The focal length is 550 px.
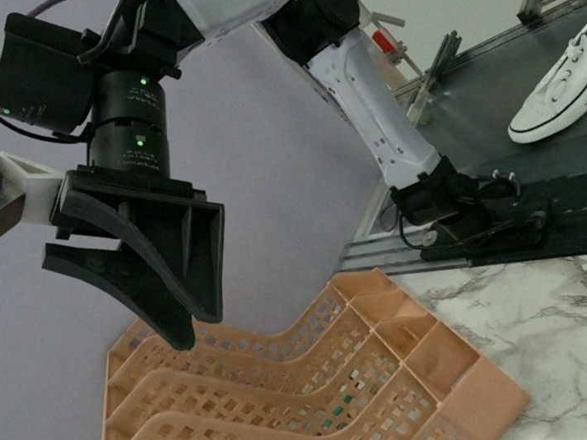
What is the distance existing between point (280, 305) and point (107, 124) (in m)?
0.565

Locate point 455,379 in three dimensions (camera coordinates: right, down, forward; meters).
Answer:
(0.186, 0.183, 0.623)

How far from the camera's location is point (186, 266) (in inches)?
14.53

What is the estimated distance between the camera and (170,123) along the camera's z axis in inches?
34.24

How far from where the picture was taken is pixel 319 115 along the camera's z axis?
105.4 cm

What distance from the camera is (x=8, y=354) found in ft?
2.279

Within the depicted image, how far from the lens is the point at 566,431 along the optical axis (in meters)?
0.506

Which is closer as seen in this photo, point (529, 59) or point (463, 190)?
point (463, 190)

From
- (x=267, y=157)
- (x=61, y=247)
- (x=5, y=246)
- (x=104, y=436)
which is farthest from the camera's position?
(x=267, y=157)

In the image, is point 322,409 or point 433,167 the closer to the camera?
point 433,167

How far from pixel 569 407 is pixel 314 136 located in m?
0.659

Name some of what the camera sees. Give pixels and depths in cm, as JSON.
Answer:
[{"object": "light brown organizer tray", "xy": [164, 428], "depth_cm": 68.7}]

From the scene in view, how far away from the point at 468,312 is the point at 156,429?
0.397 meters

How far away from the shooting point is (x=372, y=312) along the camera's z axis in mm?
760

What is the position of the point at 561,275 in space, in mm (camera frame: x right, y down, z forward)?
(311, 64, 620)

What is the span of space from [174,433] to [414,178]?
390mm

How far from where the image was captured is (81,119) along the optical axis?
42.1cm

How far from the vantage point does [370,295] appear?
0.752 metres
